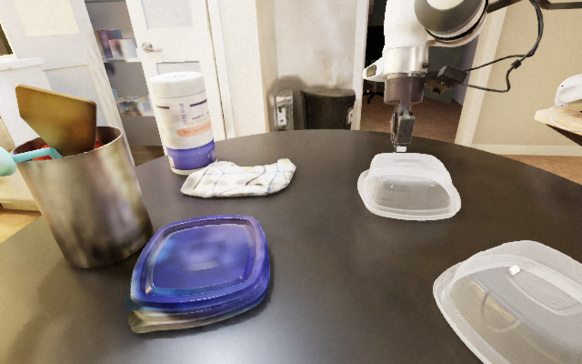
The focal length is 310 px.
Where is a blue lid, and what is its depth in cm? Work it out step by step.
Location: (192, 261)
Edge pixels: (133, 269), (268, 255)
Apparent size = √((268 − 133)² + (269 − 255)²) = 136 px
True size ≈ 17.3 cm
Depth = focal length × true size / apparent size = 310 × 17.3 / 136 = 39.4 cm
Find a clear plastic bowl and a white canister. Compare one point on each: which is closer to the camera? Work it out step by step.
Clear plastic bowl: at (407, 196), depth ≈ 50.7 cm
White canister: at (188, 141), depth ≈ 65.8 cm
Compare the depths: 50.7 < 65.8
Closer to the camera: clear plastic bowl
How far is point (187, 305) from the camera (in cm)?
34.7
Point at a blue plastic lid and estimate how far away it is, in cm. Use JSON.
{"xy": [250, 305], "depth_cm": 36.9}
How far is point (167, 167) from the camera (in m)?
0.73
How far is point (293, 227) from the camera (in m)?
0.51
